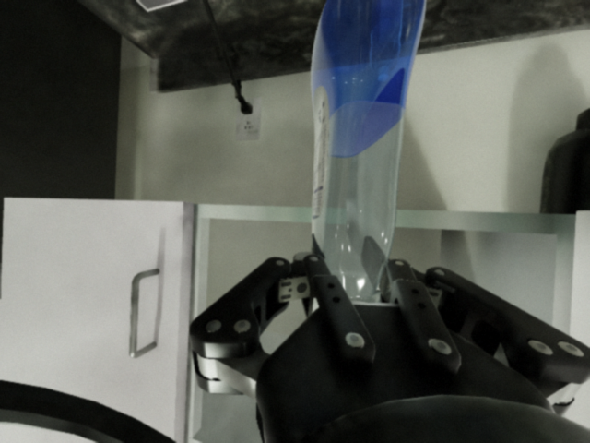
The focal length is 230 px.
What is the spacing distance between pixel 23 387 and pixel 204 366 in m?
0.042

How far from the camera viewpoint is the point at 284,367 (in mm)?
67

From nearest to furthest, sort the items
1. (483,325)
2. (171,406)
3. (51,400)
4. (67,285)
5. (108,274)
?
(51,400) < (483,325) < (171,406) < (108,274) < (67,285)

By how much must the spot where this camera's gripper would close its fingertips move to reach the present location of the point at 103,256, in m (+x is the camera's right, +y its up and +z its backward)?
(-0.312, -0.032, -0.159)

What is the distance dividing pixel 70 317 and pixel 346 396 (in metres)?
0.472

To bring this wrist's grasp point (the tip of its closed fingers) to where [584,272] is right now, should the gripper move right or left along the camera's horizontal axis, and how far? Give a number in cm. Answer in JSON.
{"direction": "right", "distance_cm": 18.1}

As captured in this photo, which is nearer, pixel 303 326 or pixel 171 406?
pixel 303 326

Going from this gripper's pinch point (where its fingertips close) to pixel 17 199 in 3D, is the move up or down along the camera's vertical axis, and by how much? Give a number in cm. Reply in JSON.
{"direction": "up", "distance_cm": 5.6}

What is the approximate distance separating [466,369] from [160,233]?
0.326 meters

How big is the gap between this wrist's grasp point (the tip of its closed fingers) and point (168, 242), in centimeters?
23.5

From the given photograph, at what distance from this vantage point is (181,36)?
24.04 inches

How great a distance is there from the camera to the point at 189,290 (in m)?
0.305

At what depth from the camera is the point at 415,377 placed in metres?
0.066

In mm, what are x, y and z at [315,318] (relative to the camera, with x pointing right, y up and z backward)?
(8, -37, -86)

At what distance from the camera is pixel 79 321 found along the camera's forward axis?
34.3 centimetres

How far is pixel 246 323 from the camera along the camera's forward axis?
7.8cm

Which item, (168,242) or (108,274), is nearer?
(168,242)

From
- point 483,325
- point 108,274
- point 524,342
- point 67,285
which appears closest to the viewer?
point 524,342

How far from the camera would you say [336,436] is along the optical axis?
38 mm

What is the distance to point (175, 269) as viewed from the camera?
291 mm

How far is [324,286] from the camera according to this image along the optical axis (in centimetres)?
9.3

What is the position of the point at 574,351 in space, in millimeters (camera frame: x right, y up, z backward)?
(90, -42, -73)

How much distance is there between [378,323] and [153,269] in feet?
1.016

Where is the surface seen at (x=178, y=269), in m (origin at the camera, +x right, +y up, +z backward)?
(-0.149, -0.062, -0.290)

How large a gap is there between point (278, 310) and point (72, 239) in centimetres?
40.6

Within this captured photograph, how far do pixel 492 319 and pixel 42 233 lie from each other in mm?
564

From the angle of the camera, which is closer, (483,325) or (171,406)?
(483,325)
